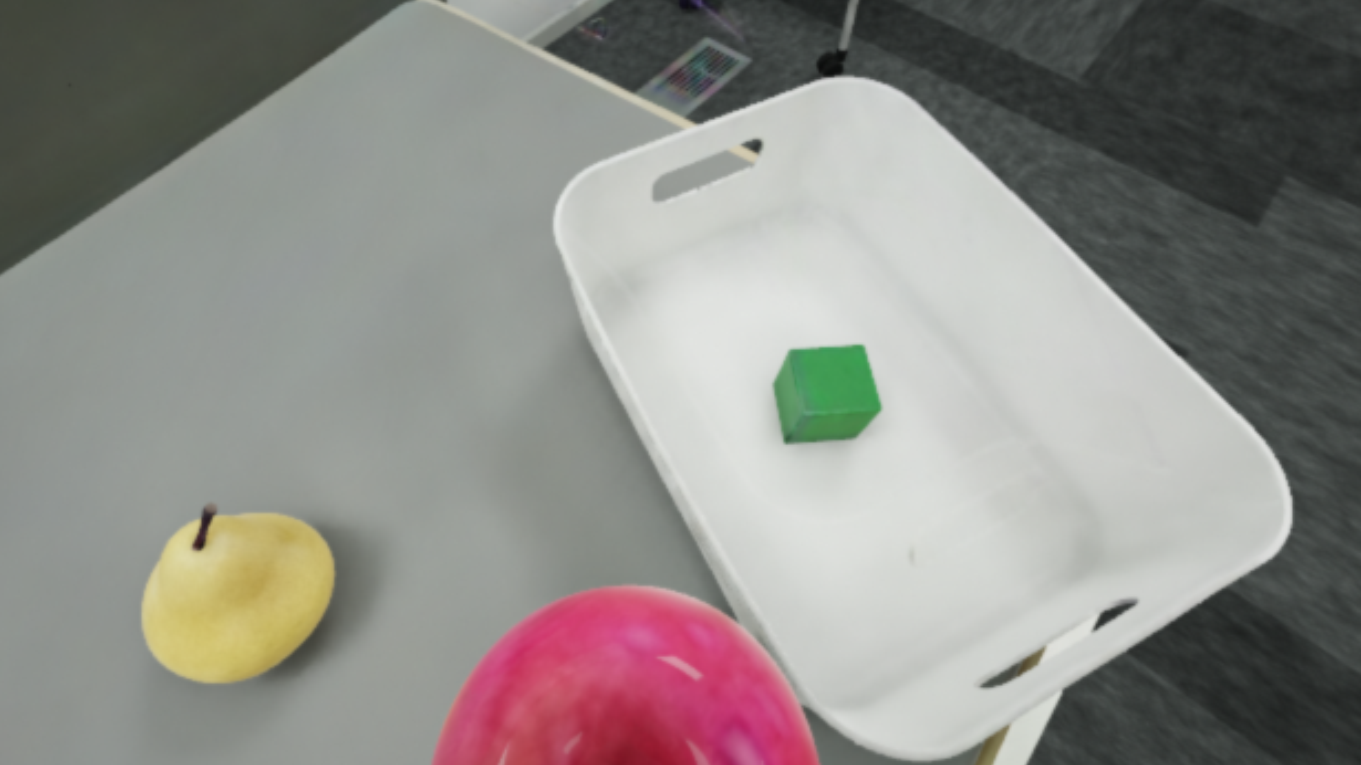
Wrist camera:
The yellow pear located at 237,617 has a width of 67 mm.
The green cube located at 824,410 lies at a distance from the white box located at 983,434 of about 106 mm.
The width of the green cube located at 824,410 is 53 mm.
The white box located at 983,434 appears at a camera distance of 349 mm.
